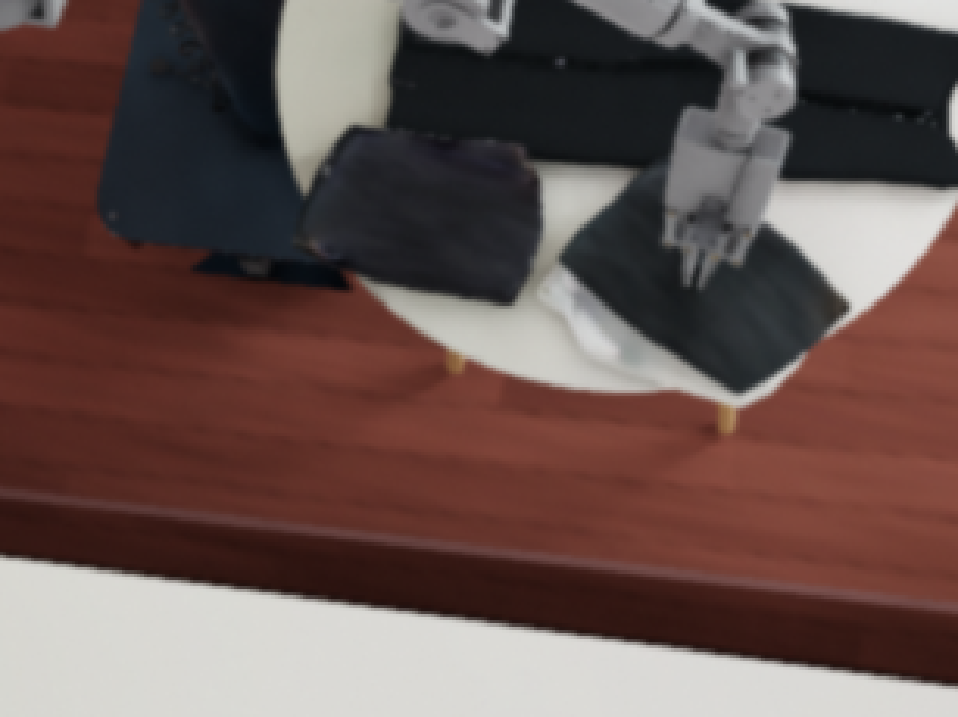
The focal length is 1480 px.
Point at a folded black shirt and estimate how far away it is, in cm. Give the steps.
Location: (447, 219)
Edge pixels: (309, 191), (542, 230)
Size in pixels = sqrt((542 - 309)^2 + (230 - 191)^2) = 236 px
True size: about 26.2 cm
Distance = focal length * true size / size in pixels = 1480 * 26.2 / 236 = 164.3 cm
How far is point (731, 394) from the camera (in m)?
1.540
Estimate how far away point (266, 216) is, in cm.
223.2
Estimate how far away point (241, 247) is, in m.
2.224
